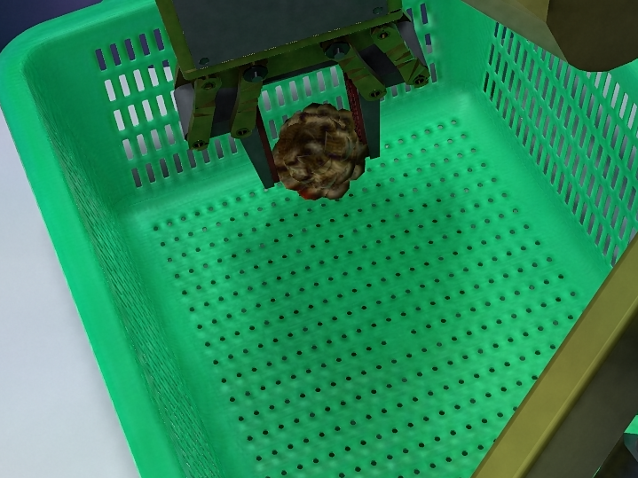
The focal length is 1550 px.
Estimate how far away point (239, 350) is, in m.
0.715
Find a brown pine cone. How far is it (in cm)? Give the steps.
Pixel: (314, 146)
Edge pixels: (299, 112), (340, 197)
Apparent size = sqrt((340 - 299)^2 + (197 - 112)^2) = 94 px
True size ≈ 4.5 cm
Distance from the camera = focal length * true size / apparent size = 1550 * 4.5 / 94 = 74.2 cm
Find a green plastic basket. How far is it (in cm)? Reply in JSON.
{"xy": [55, 79], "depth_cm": 73.6}
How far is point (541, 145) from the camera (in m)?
0.775
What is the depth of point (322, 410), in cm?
68.5
